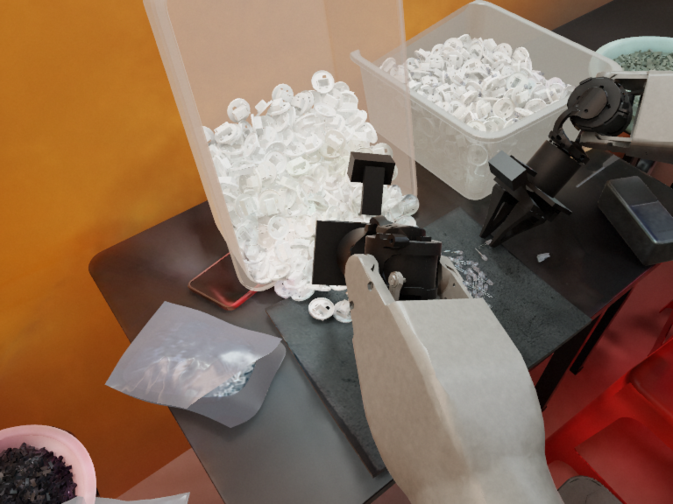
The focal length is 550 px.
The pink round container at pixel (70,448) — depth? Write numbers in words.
Fifty-eight centimetres
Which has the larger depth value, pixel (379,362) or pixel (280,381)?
Pixel (280,381)
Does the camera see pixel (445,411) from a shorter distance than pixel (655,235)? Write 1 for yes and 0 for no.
1
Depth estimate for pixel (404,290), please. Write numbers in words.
Forty-two centimetres
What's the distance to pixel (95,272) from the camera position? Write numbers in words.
Seventy-eight centimetres
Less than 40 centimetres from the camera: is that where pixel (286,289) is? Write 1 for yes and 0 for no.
0
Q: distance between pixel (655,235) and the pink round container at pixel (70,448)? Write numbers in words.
Seventy-six centimetres
